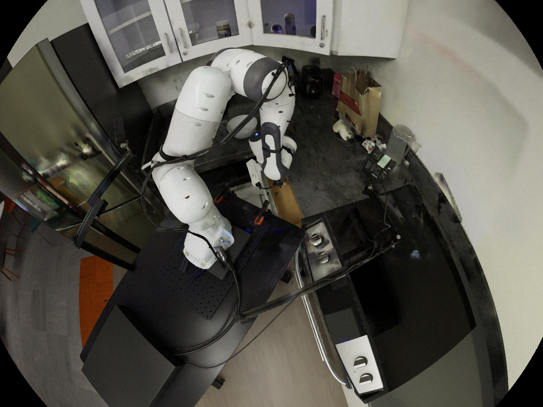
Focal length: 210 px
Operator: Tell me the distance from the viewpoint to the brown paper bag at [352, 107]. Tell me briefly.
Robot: It's roughly 92.9 cm from the lens.
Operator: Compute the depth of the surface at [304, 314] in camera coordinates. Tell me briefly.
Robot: Roughly 138.5 cm.
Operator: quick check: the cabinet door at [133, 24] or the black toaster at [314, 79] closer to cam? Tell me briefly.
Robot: It looks like the cabinet door is nearer.
